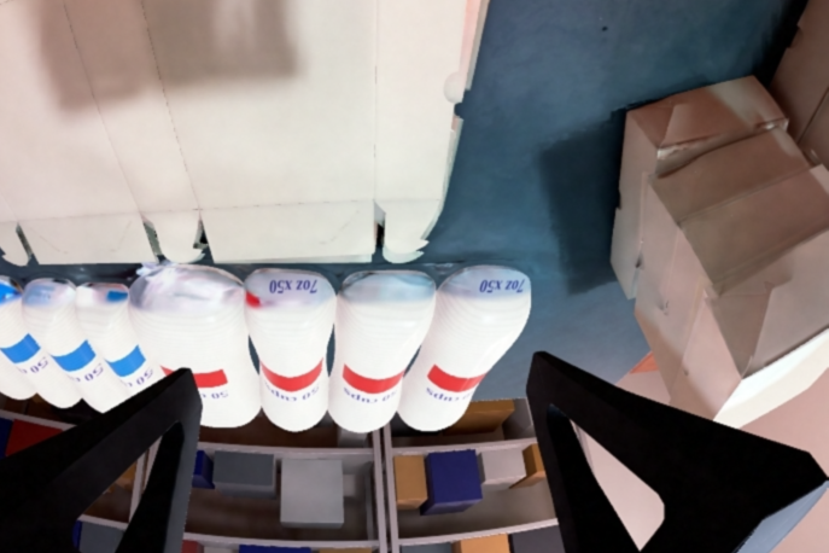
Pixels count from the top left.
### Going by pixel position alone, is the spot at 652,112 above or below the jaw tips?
above

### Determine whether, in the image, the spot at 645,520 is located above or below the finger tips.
below

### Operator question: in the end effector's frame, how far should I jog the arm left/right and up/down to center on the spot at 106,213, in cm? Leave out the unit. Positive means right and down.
[-20.5, +3.3]

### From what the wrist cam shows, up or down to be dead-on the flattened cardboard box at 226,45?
up

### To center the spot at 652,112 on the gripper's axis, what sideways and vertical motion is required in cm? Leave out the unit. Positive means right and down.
[+21.8, -5.3]

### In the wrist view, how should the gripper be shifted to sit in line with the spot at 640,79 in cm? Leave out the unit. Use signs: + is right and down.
[+20.9, -7.6]

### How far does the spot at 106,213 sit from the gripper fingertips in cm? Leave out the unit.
30.9

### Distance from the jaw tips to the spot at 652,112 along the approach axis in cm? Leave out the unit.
20.1

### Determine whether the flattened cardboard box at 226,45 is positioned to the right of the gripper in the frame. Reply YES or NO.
NO

